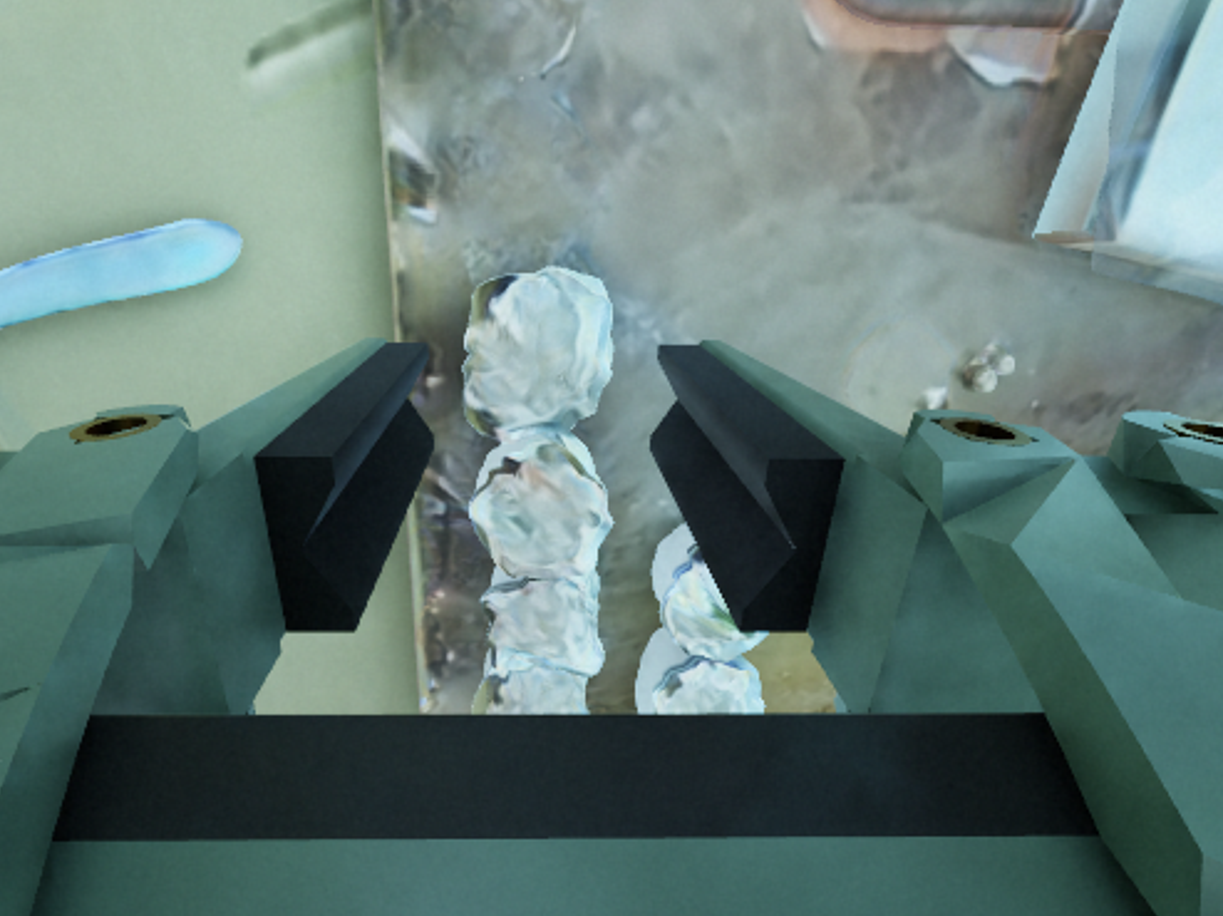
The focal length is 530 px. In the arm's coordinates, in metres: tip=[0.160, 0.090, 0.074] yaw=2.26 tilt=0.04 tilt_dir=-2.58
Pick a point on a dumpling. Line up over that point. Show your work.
Dumpling: pixel (534, 361)
Where the gripper would land: (541, 377)
Offset right in the picture ≈ -0.002 m
Offset up in the picture ≈ 0.004 m
Picture right, in the arm's axes = (cos(yaw), sin(yaw)) = (cos(2.26), sin(2.26)) = (-0.636, 0.772)
Picture up, in the arm's axes = (-sin(yaw), cos(yaw)) = (-0.772, -0.636)
Move = offset right * picture right + offset up * picture up = -0.002 * (-0.636, 0.772) + 0.004 * (-0.772, -0.636) = (-0.002, -0.004) m
New position = tip + move = (0.160, 0.090) + (-0.002, -0.004) = (0.158, 0.086) m
Distance to move = sqrt((-0.002)^2 + (-0.004)^2) = 0.004 m
Lined up to begin with (within 0.02 m)? 0.004 < 0.02, so yes
